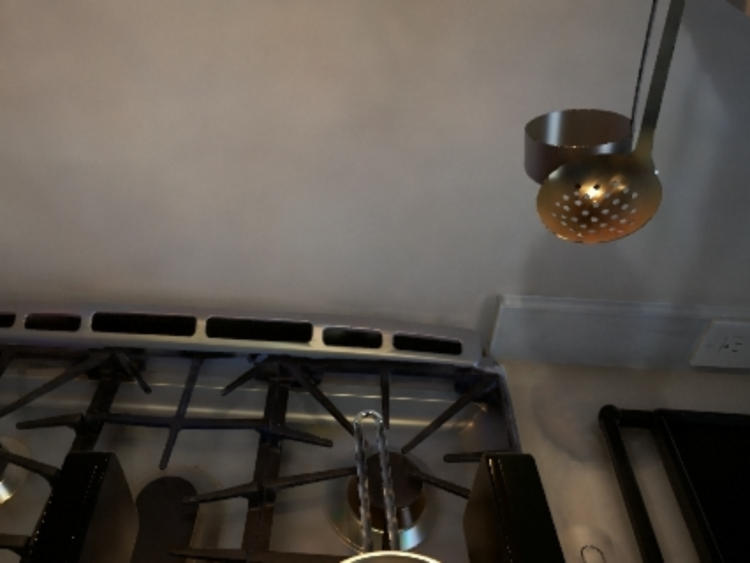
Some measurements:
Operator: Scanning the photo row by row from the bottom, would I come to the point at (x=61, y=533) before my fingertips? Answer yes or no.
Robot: yes
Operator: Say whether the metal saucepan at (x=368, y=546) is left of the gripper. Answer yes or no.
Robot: no
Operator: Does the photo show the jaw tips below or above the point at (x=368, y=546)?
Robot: above
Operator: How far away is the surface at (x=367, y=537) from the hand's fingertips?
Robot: 0.440m
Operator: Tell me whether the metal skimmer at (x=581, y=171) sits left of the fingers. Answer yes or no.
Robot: no
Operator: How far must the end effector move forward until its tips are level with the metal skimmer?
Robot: 0.322m
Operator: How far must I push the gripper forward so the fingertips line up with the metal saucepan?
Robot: 0.189m
